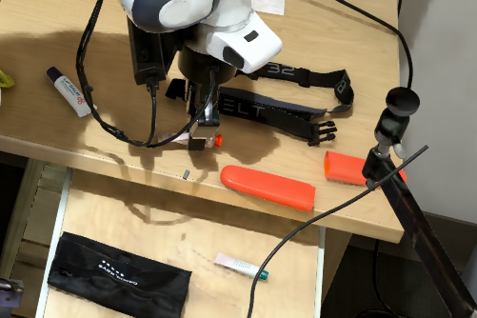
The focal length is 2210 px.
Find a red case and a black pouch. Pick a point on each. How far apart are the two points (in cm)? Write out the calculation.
Red case: pixel (260, 184), depth ≈ 278.9 cm
Black pouch: pixel (103, 269), depth ≈ 269.1 cm
Difference in the image plane ≈ 21.7 cm
Depth difference = 278.9 - 269.1 = 9.8 cm
Straight-line distance = √(difference in the image plane² + depth difference²) = √(21.7² + 9.8²) = 23.8 cm
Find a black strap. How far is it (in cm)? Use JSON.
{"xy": [270, 113], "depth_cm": 289.3}
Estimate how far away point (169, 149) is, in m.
2.823
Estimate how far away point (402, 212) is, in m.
2.331
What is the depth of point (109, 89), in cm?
288.4
